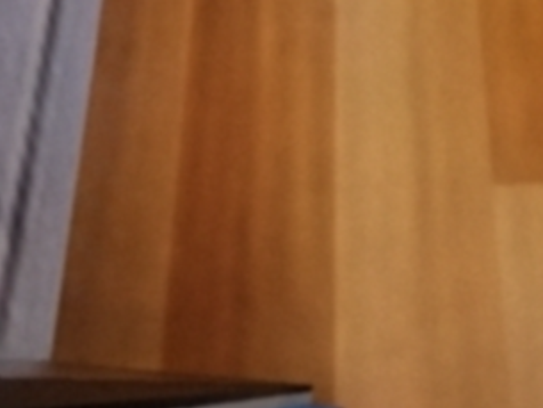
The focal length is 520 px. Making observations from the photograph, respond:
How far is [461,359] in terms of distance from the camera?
0.085 metres

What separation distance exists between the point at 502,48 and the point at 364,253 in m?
0.052

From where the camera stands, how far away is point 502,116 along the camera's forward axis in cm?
9.7

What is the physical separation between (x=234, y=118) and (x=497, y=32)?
58 mm

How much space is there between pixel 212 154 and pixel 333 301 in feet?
0.127

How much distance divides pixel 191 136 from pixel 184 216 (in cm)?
1.7

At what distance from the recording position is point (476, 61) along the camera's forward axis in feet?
0.335

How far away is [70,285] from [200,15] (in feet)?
0.204

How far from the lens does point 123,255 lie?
10.7cm

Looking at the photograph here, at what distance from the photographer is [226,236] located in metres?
0.103

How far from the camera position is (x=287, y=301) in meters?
0.096

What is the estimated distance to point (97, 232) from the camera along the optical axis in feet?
0.360

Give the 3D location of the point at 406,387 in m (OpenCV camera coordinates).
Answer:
(0.024, 0.032, 0.086)

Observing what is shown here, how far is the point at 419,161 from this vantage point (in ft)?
0.323

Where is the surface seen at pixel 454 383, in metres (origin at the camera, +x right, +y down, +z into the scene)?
(0.032, 0.031, 0.084)

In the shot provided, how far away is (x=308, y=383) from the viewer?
9.1 centimetres

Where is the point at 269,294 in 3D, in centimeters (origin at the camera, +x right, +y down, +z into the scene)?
(0.1, 1.7, 9.7)
